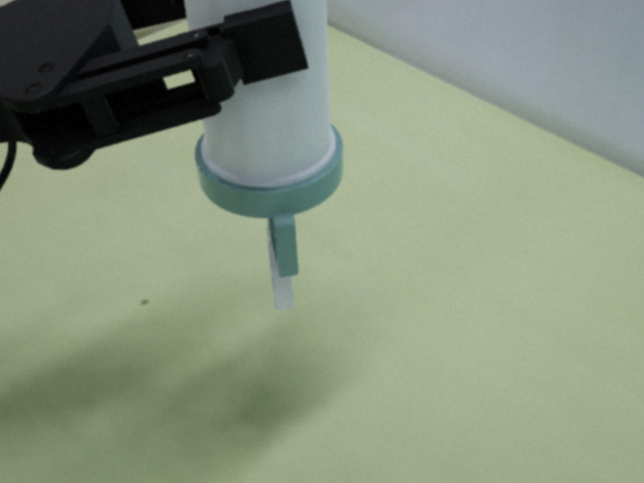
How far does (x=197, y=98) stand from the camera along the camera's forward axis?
0.240m

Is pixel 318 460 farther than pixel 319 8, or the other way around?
pixel 318 460

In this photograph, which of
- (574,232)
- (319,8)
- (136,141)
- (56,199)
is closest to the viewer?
(319,8)

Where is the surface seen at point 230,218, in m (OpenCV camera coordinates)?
(-0.050, -0.013, 0.466)

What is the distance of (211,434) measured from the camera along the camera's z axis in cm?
35.9

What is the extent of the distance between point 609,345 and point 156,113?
9.82 inches

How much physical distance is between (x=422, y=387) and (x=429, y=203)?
130 millimetres

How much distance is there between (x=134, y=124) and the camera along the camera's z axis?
23.3 centimetres

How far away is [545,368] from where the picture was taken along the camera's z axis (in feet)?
1.237

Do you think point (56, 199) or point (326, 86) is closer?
point (326, 86)

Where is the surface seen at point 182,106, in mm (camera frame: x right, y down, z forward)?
(-39, -38, 235)

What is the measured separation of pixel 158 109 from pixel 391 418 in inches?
7.19

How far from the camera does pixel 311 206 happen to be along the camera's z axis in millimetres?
282

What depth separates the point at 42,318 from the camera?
1.362 ft

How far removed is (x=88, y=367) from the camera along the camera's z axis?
0.390 m

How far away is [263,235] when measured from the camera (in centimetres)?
45.5

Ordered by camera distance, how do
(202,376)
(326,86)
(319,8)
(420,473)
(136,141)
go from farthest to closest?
(136,141) > (202,376) > (420,473) > (326,86) > (319,8)

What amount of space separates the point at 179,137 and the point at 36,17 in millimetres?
270

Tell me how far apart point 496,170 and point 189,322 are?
20.2 centimetres

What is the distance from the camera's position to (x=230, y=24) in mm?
230

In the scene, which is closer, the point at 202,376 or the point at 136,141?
the point at 202,376

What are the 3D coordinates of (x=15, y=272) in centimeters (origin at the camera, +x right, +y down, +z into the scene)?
(-15.7, 1.6, 44.1)
